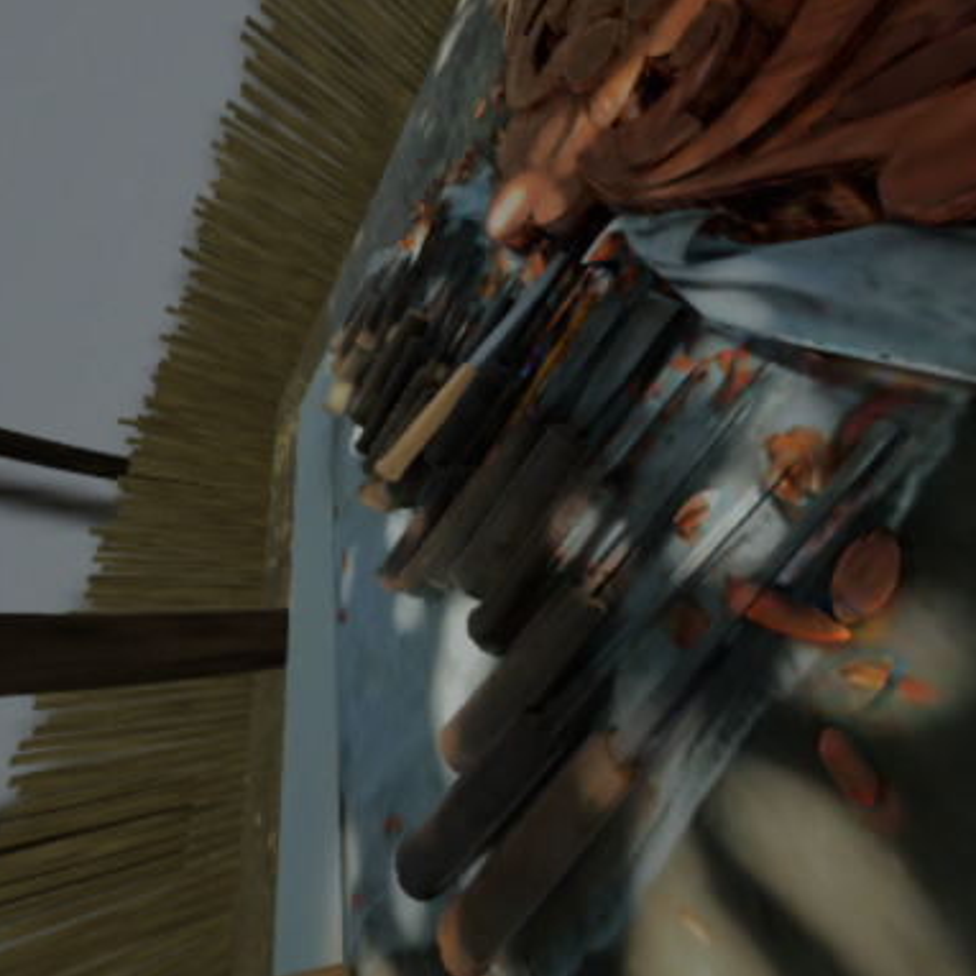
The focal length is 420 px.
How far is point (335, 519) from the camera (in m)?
0.58
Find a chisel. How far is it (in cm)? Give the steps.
Position in the image: (486, 550)
Edge pixels: (461, 592), (671, 300)
Span in the image = sqrt((671 - 461)^2 + (592 - 300)^2) = 360 px
Actual span: about 21.2 cm
Distance = focal length * actual span / span in the image = 420 * 21.2 / 360 = 24.7 cm
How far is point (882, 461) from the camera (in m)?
0.15
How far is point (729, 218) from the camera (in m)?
0.20
